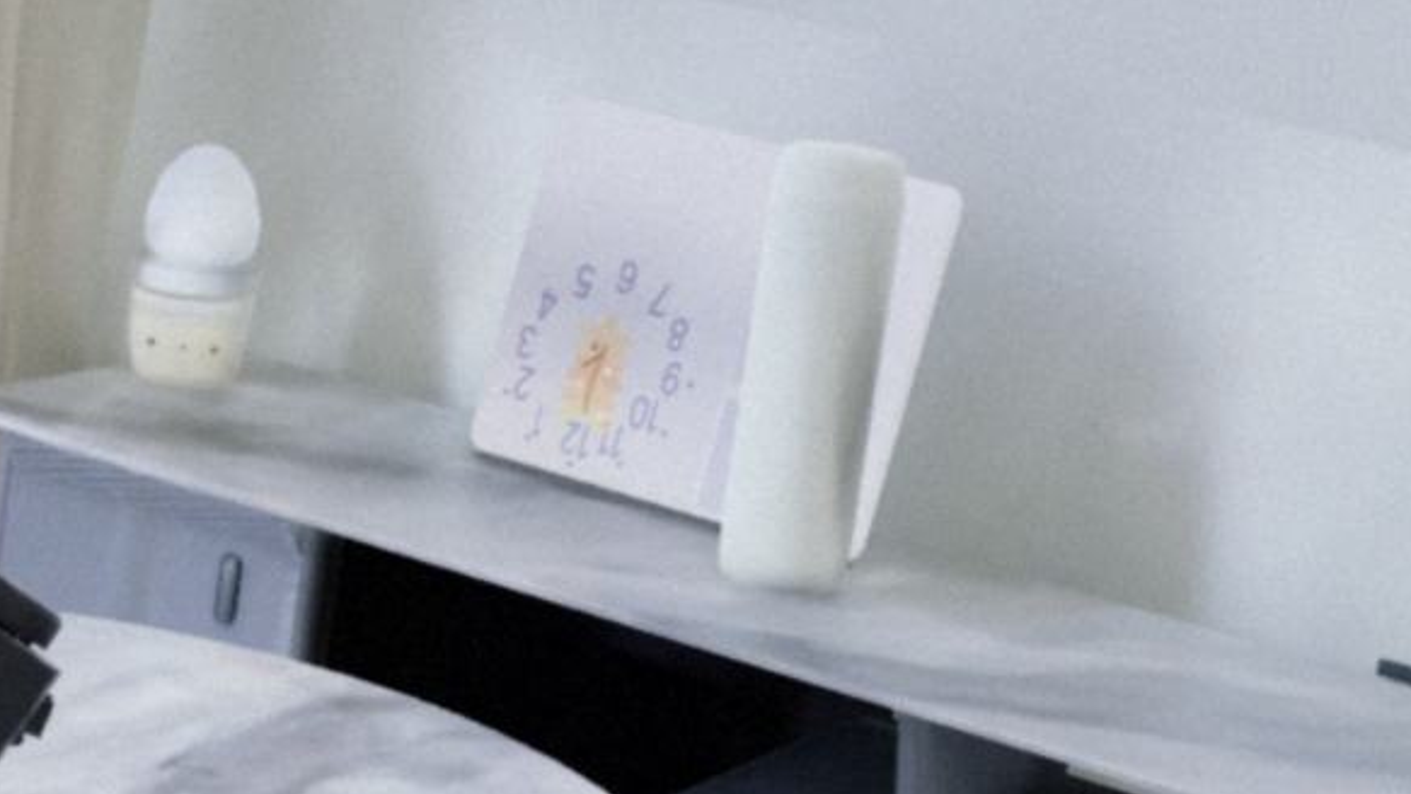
The off-white cylinder at [799, 531] measures 0.10 m across.
Physically, the small cream appliance at [182, 260] is about 0.20 m in length.
From the image, the width of the small cream appliance at [182, 260] is estimated at 0.11 m.
The distance from the camera to the small cream appliance at [182, 260] is 3.35 m.
In real life, the off-white cylinder at [799, 531] is about 0.34 m long.
The Euclidean distance from the small cream appliance at [182, 260] to the off-white cylinder at [799, 531] measures 0.65 m.
